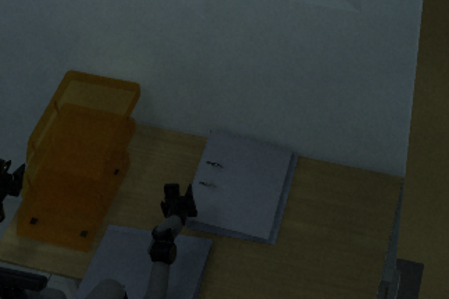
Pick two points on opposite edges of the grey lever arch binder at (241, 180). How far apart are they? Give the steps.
Actual size ≈ 34.2 cm
Edge pixels: (228, 236), (252, 140)
Size in the image = √((252 - 228)² + (236 - 140)²) = 99 px
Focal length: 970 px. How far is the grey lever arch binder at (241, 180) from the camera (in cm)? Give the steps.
Distance from the camera = focal length × actual size / size in the image = 970 × 34.2 / 99 = 335.1 cm
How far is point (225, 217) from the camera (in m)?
3.050
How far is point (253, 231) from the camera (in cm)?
303.3
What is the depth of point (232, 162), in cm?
318.9
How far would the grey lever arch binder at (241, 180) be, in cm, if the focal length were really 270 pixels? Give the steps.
Distance from the camera = focal length × actual size / size in the image = 270 × 34.2 / 99 = 93.3 cm
